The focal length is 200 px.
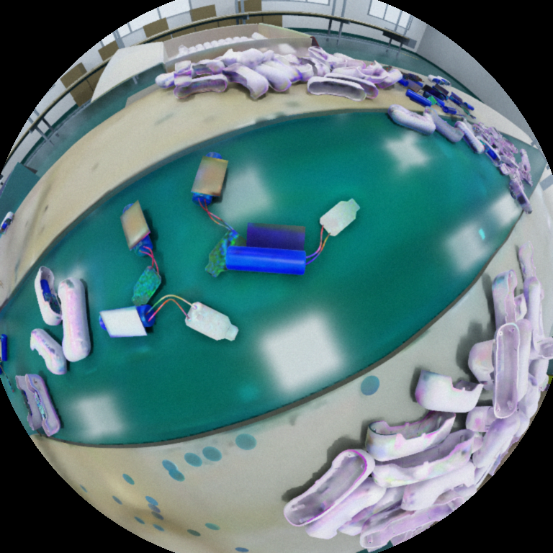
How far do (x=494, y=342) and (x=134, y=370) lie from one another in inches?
13.18

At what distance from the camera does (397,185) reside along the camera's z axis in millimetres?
188

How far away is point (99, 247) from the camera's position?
170 millimetres

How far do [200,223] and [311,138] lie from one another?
0.539 ft

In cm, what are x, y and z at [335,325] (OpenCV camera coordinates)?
(4.7, 3.9, 15.4)

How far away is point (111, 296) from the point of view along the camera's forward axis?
0.157 meters

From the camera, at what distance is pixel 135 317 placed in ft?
0.433

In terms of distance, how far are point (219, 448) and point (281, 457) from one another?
5.1cm

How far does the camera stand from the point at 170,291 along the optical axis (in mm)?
159

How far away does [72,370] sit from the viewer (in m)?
0.135

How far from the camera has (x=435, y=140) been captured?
0.221 m

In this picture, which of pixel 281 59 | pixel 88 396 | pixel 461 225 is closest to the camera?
pixel 88 396

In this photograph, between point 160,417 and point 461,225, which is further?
point 461,225

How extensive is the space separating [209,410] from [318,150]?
281mm

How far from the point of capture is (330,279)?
0.163 meters

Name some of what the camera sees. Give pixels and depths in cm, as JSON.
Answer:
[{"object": "shell", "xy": [438, 121], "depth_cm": 20.9}, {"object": "blue battery", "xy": [289, 241], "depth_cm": 15.9}, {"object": "electronic component", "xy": [153, 280], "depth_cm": 14.9}]

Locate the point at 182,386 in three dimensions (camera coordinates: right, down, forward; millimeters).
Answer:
(-79, 92, 141)
